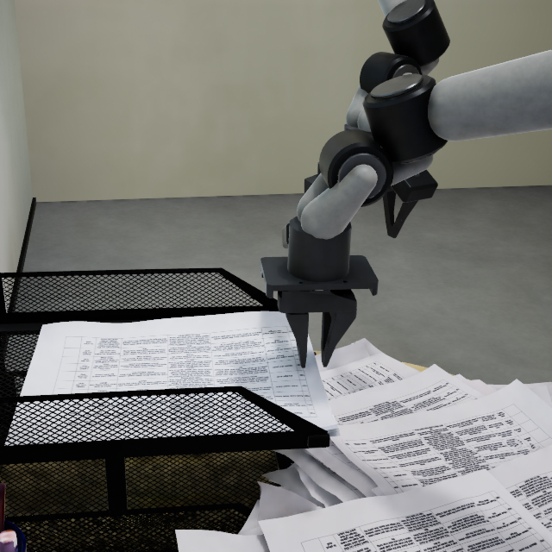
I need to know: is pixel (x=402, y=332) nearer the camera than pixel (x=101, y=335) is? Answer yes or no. no
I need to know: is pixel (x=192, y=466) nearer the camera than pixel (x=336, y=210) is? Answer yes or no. no
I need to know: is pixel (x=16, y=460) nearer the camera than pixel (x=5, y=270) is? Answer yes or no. yes
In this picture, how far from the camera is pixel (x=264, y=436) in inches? 26.8 inches
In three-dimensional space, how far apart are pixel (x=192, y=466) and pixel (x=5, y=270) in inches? 55.9 inches
